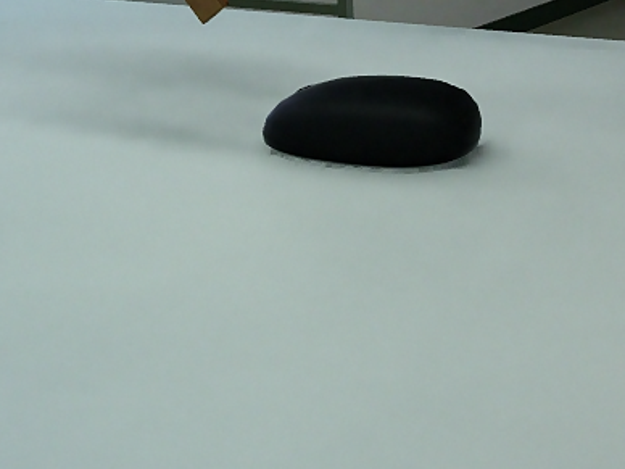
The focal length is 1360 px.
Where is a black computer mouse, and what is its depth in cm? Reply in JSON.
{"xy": [430, 124], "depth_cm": 56.6}
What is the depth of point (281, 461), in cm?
34.5
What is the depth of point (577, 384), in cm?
37.4
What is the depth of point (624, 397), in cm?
36.5
